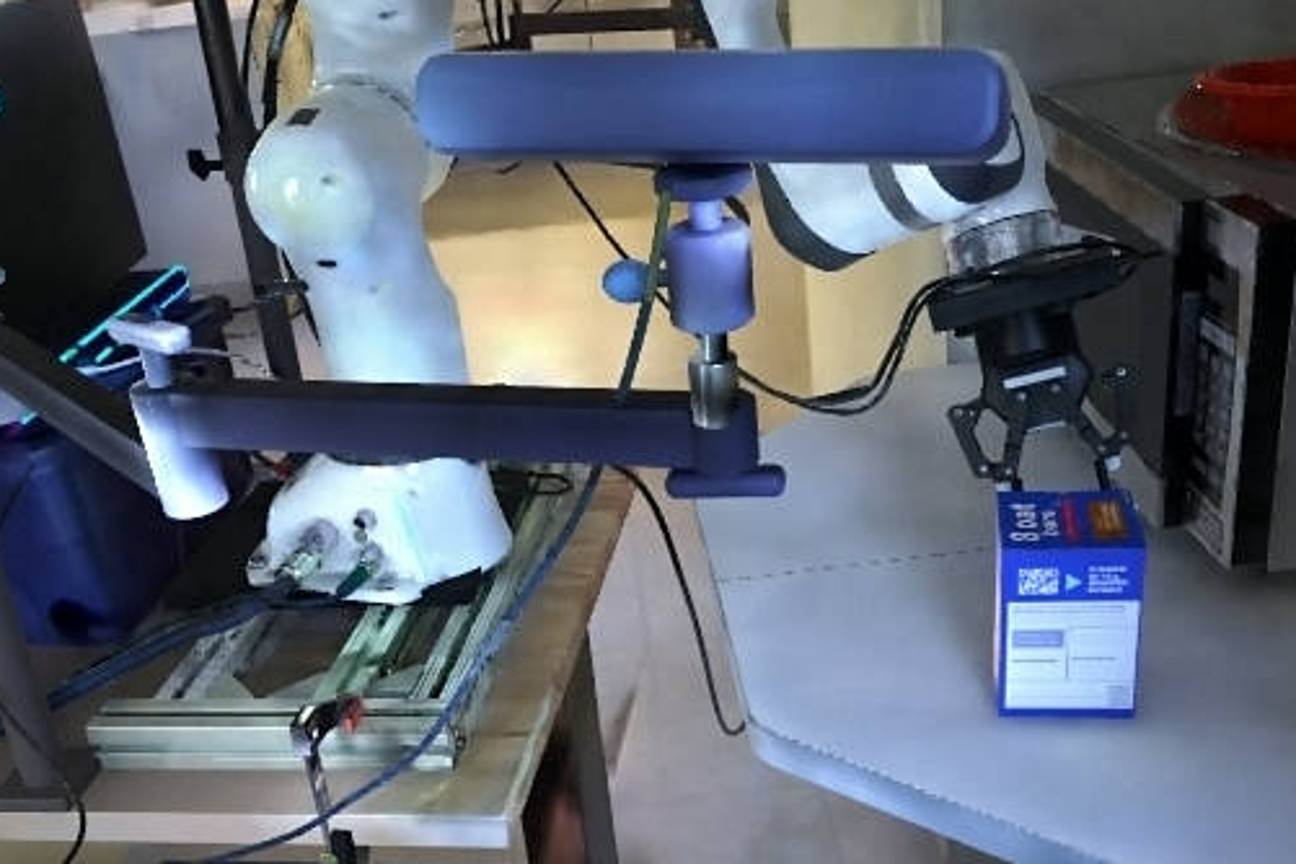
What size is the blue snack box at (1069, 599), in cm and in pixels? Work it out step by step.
Actual size ≈ 16.0 cm
Endpoints: (1067, 716), (1071, 491)
Size in pixels = √((1071 − 1067)² + (716 − 491)²) = 225 px
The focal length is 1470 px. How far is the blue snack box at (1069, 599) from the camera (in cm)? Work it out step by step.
Depth = focal length × actual size / size in pixels = 1470 × 16.0 / 225 = 104.5 cm
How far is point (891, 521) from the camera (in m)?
1.346
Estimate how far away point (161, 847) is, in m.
2.227
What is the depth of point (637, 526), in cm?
306.0
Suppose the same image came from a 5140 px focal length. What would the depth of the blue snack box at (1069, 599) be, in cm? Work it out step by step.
Depth = focal length × actual size / size in pixels = 5140 × 16.0 / 225 = 365.5 cm
